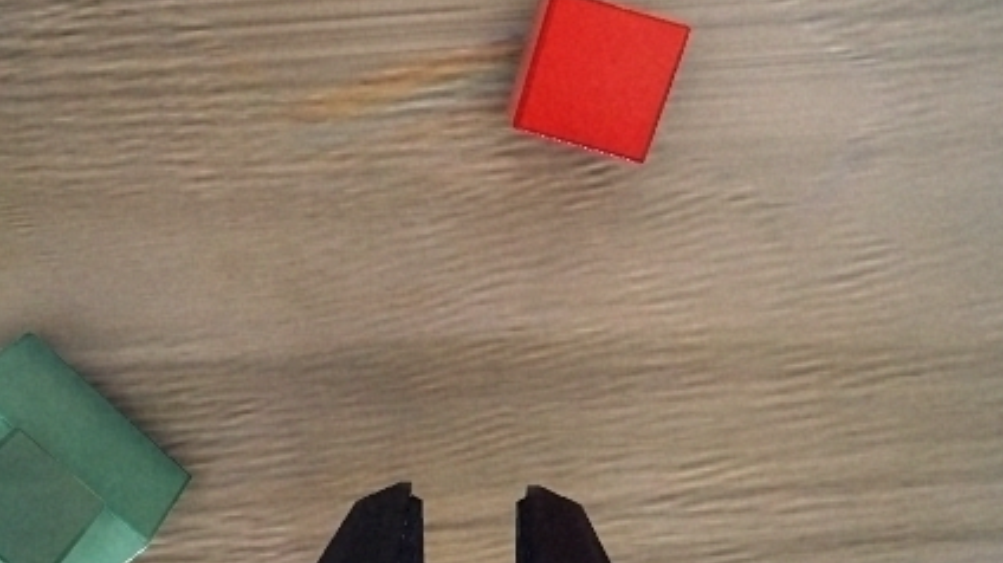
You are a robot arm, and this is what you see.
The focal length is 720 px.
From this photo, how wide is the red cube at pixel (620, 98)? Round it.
Probably around 3 centimeters.
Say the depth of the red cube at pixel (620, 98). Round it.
Its depth is about 15 centimeters.
